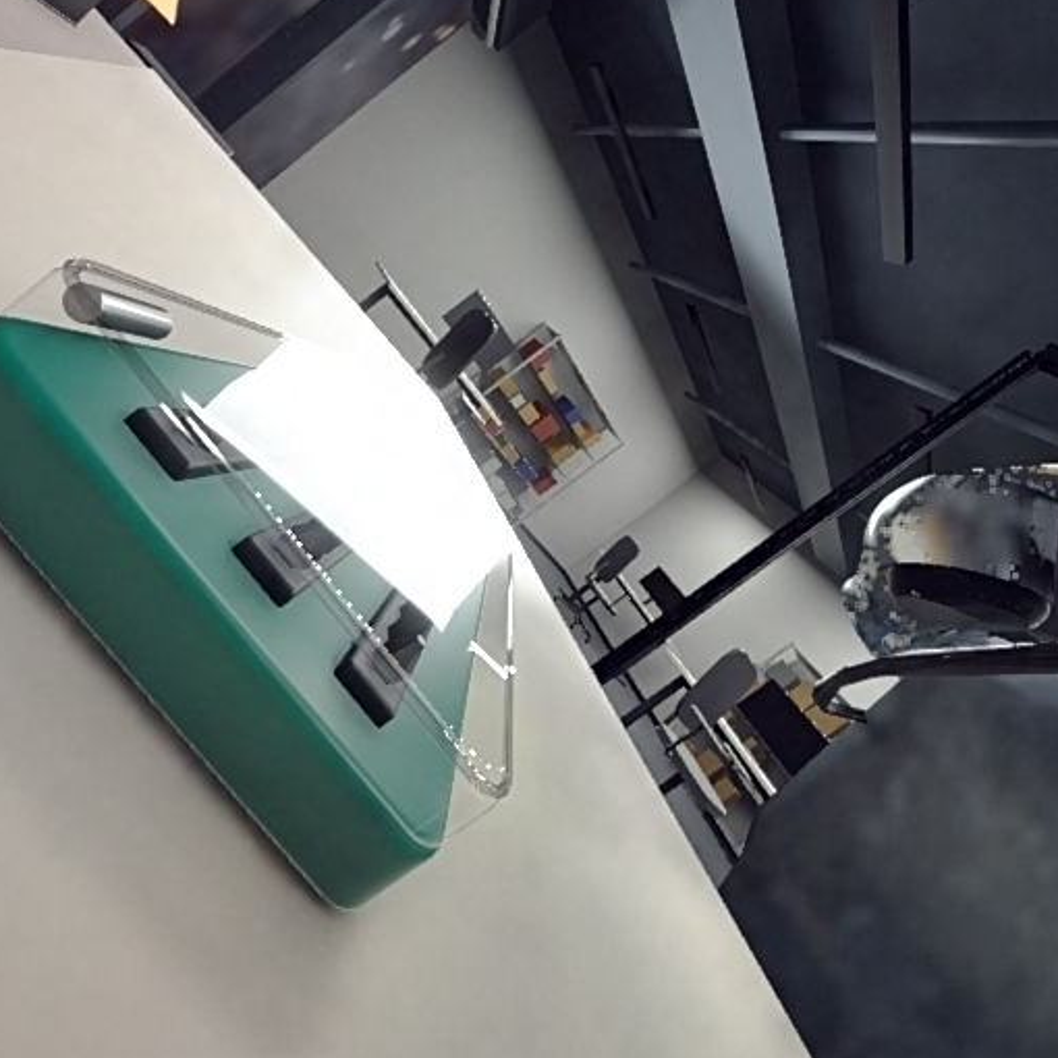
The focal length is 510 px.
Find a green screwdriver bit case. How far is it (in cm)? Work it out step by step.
Pixel: (106, 471)
Opposite edges: (40, 280), (495, 803)
Span in the image = √((495 − 40)² + (803 − 280)²) = 693 px
Actual span ≈ 9.0 cm
Depth = focal length × actual span / span in the image = 510 × 9.0 / 693 = 6.6 cm
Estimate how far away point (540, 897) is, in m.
0.122
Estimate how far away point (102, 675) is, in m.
0.067
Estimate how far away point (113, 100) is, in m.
0.256
